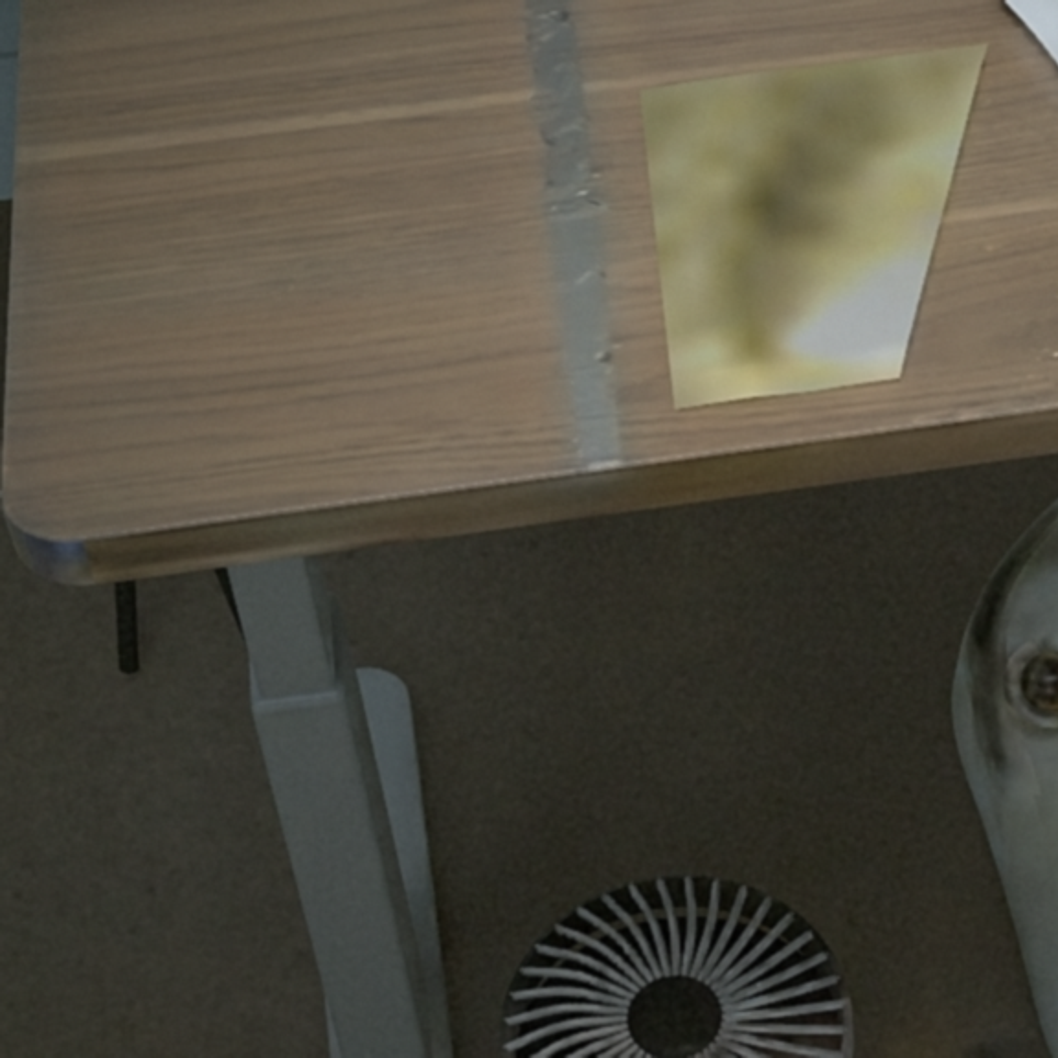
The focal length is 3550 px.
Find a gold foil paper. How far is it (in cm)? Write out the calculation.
Position in the image: (754, 287)
Opposite edges: (657, 247), (942, 212)
Span in pixels = sqrt((942 - 657)^2 + (247 - 212)^2) = 287 px
Real span: about 11.1 cm
Distance = focal length * real span / span in pixels = 3550 * 11.1 / 287 = 137.3 cm
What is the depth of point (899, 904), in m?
2.241
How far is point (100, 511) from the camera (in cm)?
128.0
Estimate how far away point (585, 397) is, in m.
1.314
